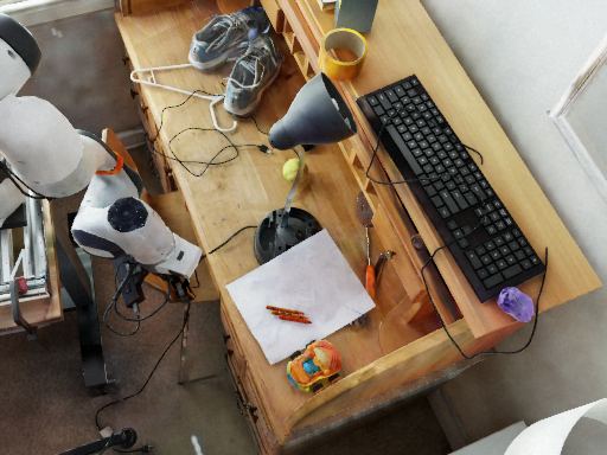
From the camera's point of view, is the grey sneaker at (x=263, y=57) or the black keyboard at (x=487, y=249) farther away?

the grey sneaker

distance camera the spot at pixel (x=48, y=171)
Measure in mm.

965 mm

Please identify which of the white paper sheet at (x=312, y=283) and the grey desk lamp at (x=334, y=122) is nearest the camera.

the grey desk lamp

